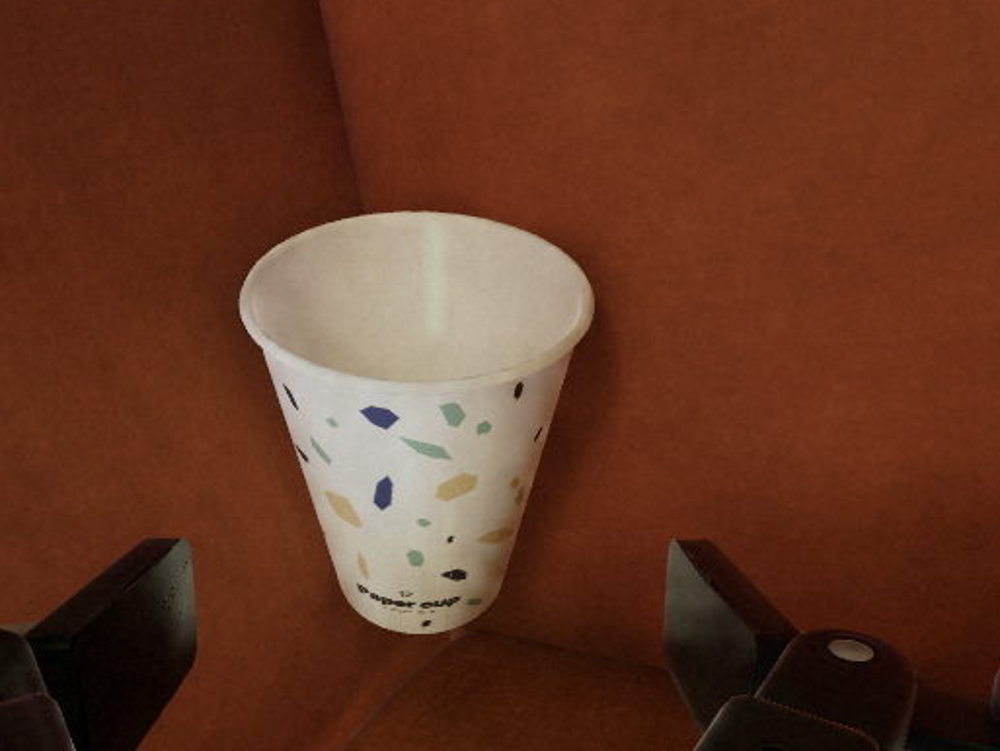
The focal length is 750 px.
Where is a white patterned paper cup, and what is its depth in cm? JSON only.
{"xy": [404, 307], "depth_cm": 23.7}
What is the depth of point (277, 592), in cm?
24.2
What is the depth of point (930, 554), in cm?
19.6
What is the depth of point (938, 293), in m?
0.169
